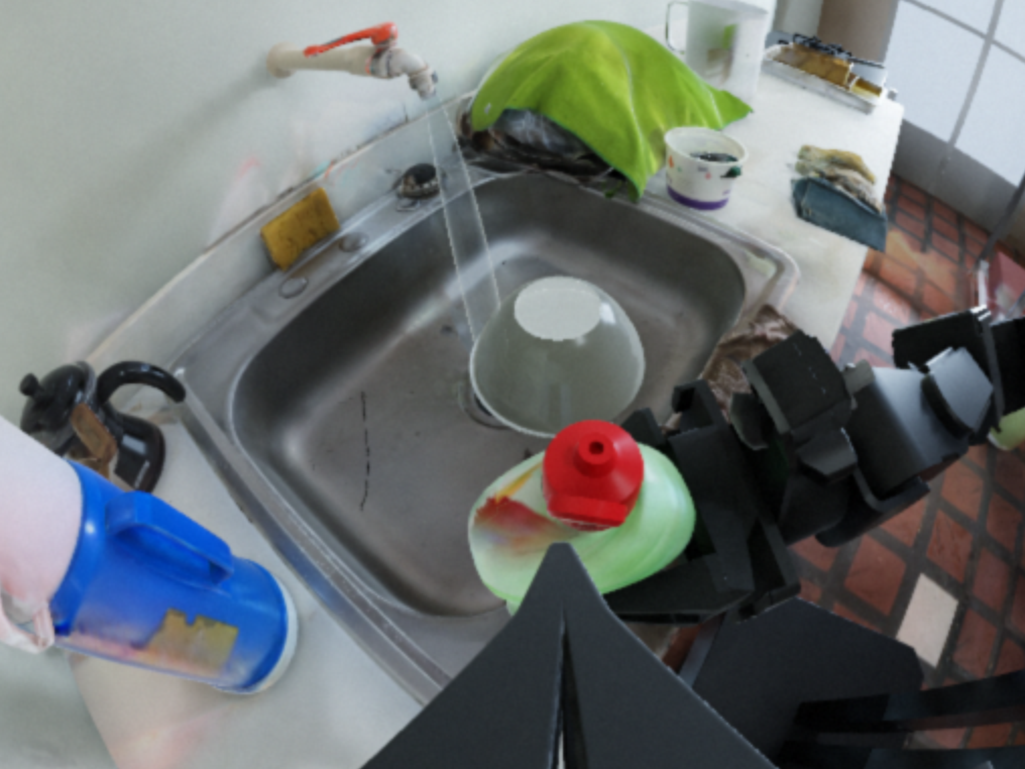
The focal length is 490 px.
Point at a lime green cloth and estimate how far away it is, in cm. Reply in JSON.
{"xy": [648, 99], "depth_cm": 63.5}
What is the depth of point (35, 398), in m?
0.313
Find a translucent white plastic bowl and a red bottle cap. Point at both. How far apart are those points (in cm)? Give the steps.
Translucent white plastic bowl: at (539, 344), depth ≈ 53.9 cm
Red bottle cap: at (602, 479), depth ≈ 12.3 cm
Difference in the image plane ≈ 9.4 cm
Depth difference = 53.9 − 12.3 = 41.6 cm
Straight-line distance = √(difference in the image plane² + depth difference²) = √(9.4² + 41.6²) = 42.6 cm
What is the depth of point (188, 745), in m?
0.291
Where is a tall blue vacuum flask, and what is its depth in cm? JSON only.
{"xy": [109, 604], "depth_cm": 17.4}
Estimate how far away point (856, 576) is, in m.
1.197
